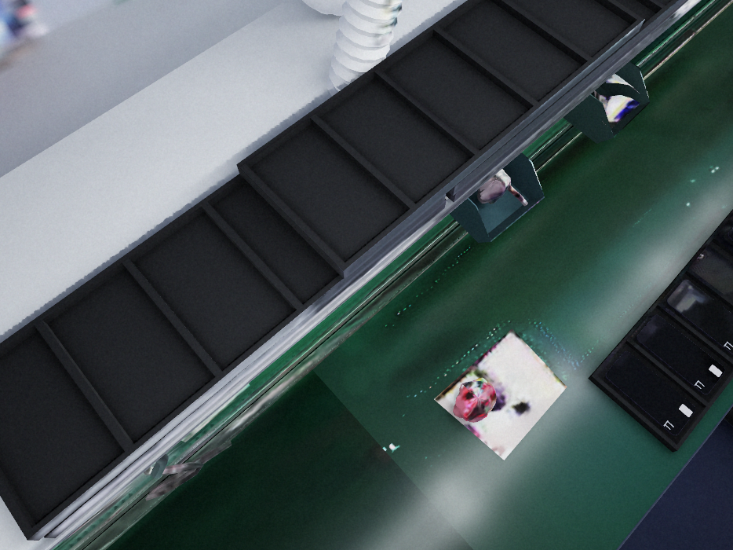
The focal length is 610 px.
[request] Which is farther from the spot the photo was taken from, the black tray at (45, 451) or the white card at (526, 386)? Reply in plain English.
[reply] Of the black tray at (45, 451) and the white card at (526, 386), the more distant from the viewpoint is the white card.
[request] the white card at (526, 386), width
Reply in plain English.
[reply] The width across the white card at (526, 386) works out to 20.2 centimetres.
